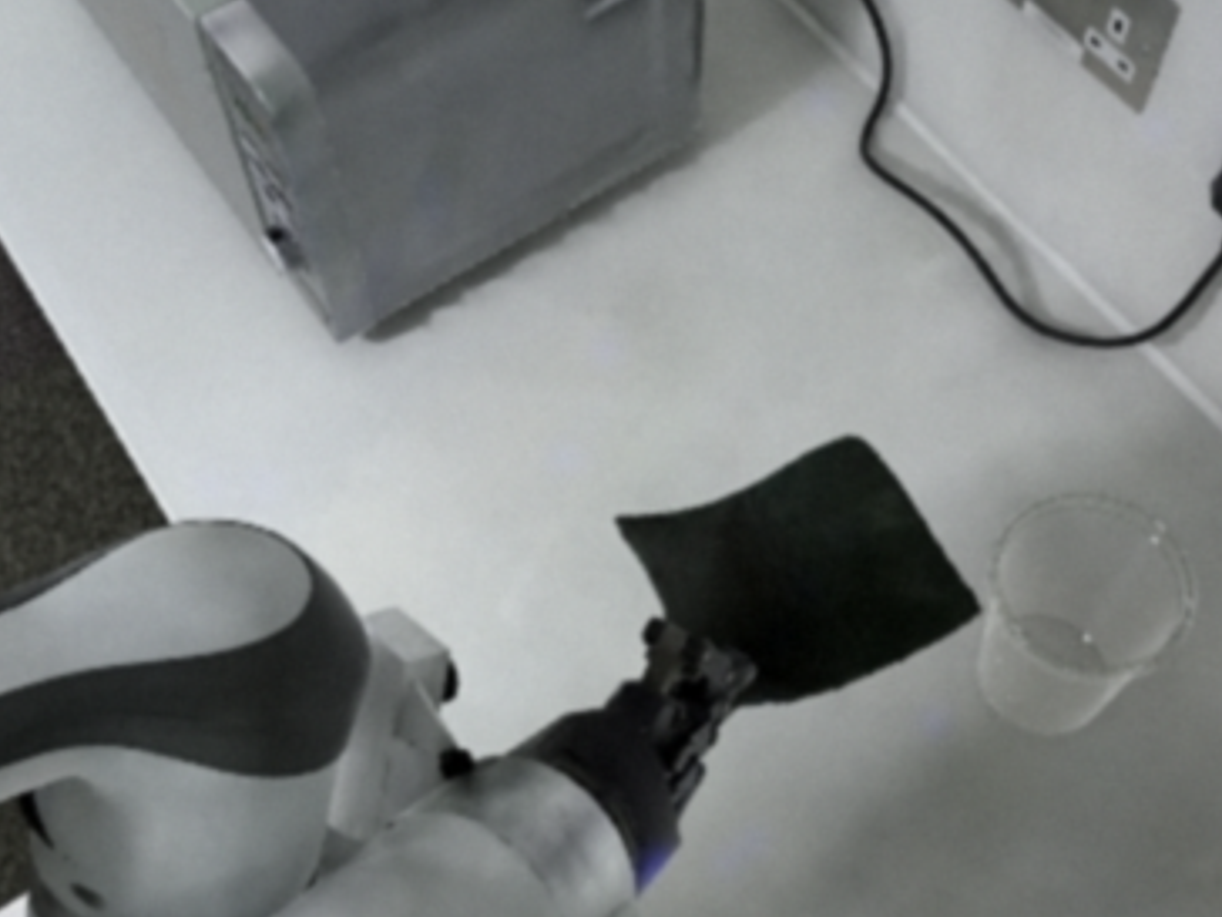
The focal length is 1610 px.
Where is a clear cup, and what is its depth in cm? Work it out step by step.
Pixel: (1082, 609)
Endpoints: (980, 647), (1188, 553)
Size in the image = √((1188 − 980)² + (647 − 553)²) = 228 px
Physical size ≈ 12.8 cm
Distance = focal length × physical size ÷ size in the image = 1610 × 12.8 ÷ 228 = 90.4 cm
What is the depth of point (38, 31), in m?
1.224
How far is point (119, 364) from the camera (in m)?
1.068
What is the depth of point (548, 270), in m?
1.087
